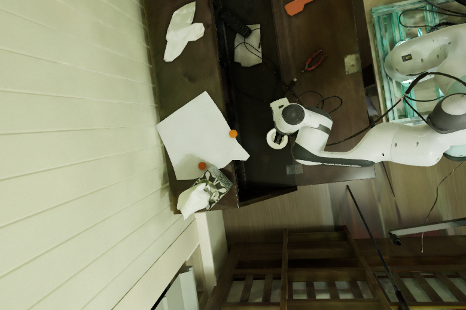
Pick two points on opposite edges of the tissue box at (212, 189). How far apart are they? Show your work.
True size ≈ 10.6 cm
Edge pixels: (200, 177), (220, 198)
Size in pixels = √((220 - 200)² + (198 - 177)²) = 29 px
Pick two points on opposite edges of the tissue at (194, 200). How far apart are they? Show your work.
True size ≈ 8.3 cm
Edge pixels: (188, 189), (200, 209)
Size in pixels = √((200 - 188)² + (209 - 189)²) = 23 px
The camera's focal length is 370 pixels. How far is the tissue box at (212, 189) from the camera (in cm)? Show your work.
Depth = focal length × true size / size in pixels = 370 × 10.6 / 29 = 135.2 cm
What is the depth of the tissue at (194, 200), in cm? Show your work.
Depth = focal length × true size / size in pixels = 370 × 8.3 / 23 = 133.5 cm
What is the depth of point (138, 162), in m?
1.298
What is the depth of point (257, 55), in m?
1.608
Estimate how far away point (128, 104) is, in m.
1.284
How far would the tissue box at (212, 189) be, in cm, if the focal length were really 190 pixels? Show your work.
Depth = focal length × true size / size in pixels = 190 × 10.6 / 29 = 69.4 cm
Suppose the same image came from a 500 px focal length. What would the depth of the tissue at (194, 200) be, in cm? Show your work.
Depth = focal length × true size / size in pixels = 500 × 8.3 / 23 = 180.4 cm
